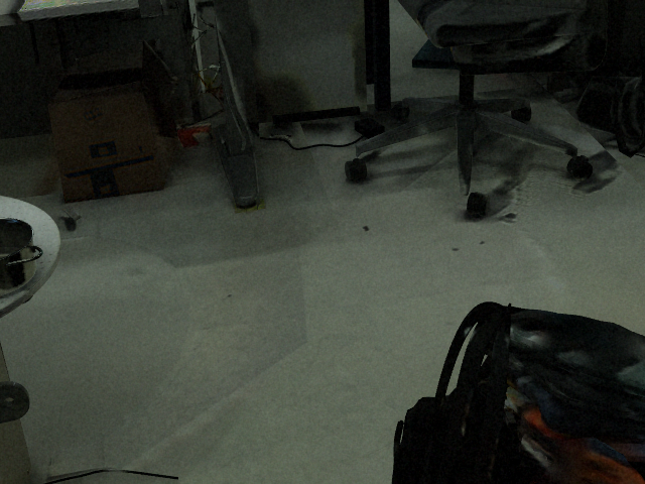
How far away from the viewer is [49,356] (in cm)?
218.2

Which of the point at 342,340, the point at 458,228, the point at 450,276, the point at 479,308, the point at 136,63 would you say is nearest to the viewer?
the point at 479,308

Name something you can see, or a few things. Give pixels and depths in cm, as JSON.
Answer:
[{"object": "big carton", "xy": [113, 119], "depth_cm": 270.9}, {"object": "bag", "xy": [439, 436], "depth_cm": 129.7}, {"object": "desk chair", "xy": [521, 48], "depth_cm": 261.2}]

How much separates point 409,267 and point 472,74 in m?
0.56

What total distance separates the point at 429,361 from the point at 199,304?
22.64 inches

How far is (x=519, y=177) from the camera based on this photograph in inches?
110.58

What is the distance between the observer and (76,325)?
2.28 metres

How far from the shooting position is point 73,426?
6.488ft

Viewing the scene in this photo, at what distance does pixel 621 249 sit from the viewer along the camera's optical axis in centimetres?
245.1

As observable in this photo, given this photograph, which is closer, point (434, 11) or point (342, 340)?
point (342, 340)

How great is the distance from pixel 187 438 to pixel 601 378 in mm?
1007

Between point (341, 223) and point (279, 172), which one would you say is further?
point (279, 172)

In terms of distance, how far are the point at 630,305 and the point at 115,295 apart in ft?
3.93

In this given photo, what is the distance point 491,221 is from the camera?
2603mm

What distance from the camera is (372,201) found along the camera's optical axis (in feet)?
8.96

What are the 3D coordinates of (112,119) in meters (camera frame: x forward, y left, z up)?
(2.708, 0.570, 0.332)

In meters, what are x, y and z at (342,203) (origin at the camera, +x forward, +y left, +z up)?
(2.729, -0.054, 0.106)

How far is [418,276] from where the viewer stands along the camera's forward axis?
2.39 meters
